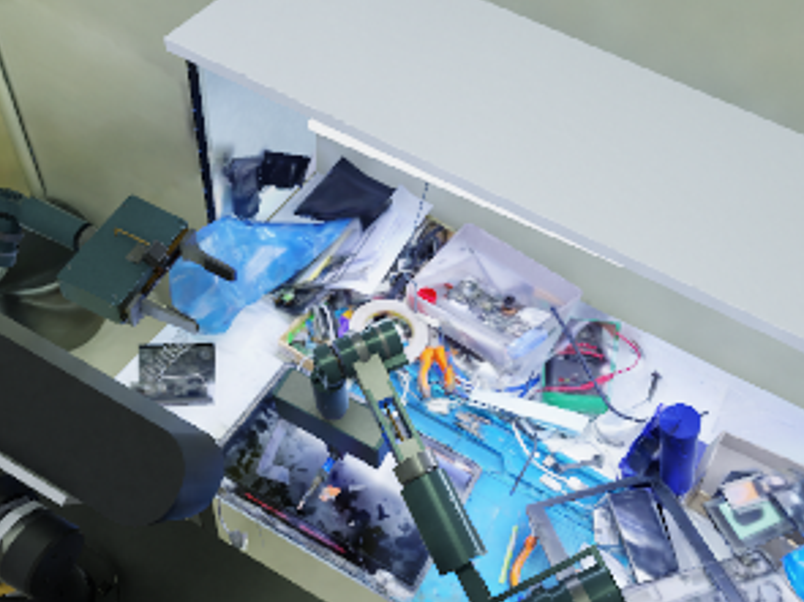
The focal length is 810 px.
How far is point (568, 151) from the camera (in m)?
0.932
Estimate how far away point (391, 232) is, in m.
1.325
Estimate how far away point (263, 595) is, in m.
0.465
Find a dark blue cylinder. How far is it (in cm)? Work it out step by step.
Location: (663, 429)
Edges: (638, 435), (700, 458)
Span in pixels = √((700 - 638)² + (458 - 435)²) = 66 px
Actual span ≈ 8.6 cm
Distance = focal length · actual span / span in pixels = 810 · 8.6 / 66 = 105.5 cm
